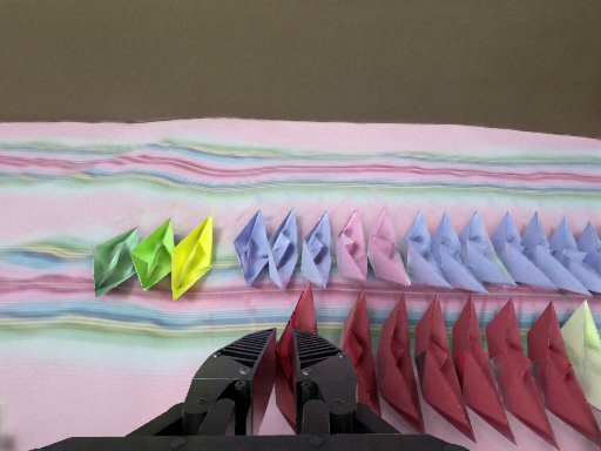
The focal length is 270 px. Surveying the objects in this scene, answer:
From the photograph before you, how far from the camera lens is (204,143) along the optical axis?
36.8 centimetres

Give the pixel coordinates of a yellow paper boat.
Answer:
[198,255]

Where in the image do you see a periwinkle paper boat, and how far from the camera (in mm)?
(417, 235), 261 mm

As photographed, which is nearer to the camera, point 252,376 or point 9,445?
point 252,376

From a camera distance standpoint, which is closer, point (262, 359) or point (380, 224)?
point (262, 359)

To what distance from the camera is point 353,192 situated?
0.309 meters

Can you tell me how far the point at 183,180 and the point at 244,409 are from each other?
291mm

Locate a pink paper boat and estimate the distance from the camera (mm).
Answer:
[384, 247], 244 mm

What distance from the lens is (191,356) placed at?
0.680ft

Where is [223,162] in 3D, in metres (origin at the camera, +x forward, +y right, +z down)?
(0.343, -0.098, -0.080)

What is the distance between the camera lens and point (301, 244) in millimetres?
264

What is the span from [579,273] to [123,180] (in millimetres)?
473

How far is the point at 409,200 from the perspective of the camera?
0.302 m

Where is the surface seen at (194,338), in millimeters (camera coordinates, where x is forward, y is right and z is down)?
(216, -86, 91)

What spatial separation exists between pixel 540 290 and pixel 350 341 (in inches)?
7.15

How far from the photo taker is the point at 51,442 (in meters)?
0.170

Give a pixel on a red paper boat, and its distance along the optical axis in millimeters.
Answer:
(404, 403), 173 millimeters

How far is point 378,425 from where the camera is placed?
74mm

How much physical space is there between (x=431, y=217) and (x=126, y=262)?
1.010 feet

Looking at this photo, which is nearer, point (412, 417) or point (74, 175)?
point (412, 417)

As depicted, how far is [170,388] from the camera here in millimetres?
193
